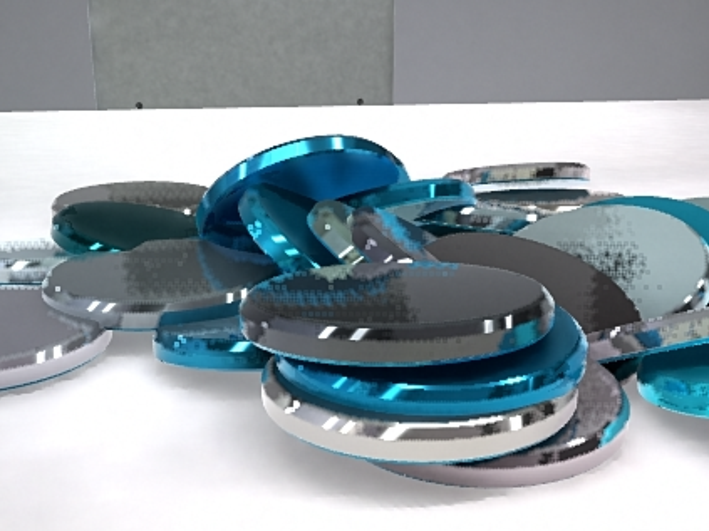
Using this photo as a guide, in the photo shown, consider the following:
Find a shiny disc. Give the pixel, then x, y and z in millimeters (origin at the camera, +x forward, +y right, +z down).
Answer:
[178,295], at (105, -19, 3)

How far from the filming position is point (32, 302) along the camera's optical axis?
110 millimetres

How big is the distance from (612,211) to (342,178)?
0.114 ft

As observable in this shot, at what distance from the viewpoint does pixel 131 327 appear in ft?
0.340

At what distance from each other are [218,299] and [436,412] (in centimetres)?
3.9

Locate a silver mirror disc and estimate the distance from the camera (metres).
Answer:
(359,438), 0.073 metres

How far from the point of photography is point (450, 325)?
7.4 centimetres

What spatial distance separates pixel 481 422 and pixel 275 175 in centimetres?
5.6

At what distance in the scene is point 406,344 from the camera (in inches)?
2.88

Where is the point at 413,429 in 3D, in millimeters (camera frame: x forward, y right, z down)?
(73, 4, 12)

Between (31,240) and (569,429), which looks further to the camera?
(31,240)

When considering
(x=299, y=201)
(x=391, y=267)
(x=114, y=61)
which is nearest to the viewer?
(x=391, y=267)

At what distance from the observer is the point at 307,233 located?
114mm

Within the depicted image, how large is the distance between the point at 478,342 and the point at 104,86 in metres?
0.551

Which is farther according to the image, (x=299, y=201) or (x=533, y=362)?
(x=299, y=201)

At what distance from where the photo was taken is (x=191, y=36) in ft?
1.951

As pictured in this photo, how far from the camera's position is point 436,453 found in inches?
2.86

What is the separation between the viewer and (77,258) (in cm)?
12.0

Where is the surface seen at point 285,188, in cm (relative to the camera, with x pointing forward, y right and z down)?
(12.4, -0.9, -1.0)
